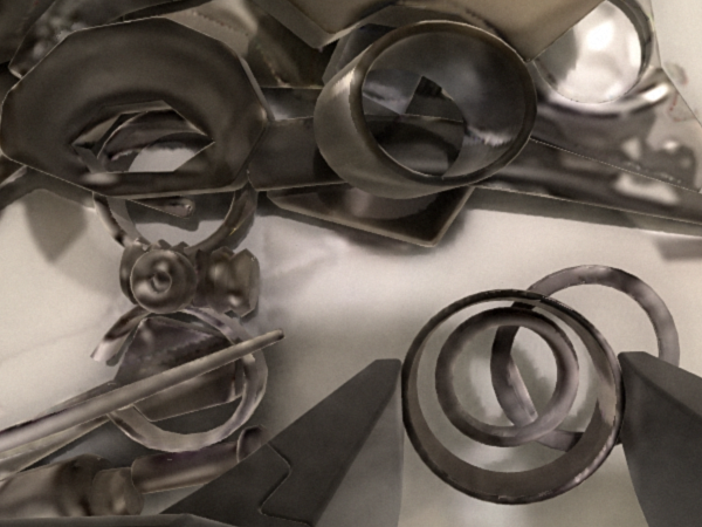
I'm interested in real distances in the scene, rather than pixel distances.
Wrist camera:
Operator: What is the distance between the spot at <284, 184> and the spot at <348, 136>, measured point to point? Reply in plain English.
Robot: The spot at <348, 136> lies at a distance from the spot at <284, 184> of about 3.4 cm.
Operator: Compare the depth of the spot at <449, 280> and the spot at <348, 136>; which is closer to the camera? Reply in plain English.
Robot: Of the spot at <449, 280> and the spot at <348, 136>, nearest the camera position is the spot at <348, 136>.
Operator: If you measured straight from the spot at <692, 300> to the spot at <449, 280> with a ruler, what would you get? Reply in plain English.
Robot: Between the spot at <692, 300> and the spot at <449, 280>, the distance is 5.2 cm.
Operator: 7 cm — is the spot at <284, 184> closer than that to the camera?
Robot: No
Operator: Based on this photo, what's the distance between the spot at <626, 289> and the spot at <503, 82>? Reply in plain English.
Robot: Going straight from the spot at <626, 289> to the spot at <503, 82> covers 4.1 cm.
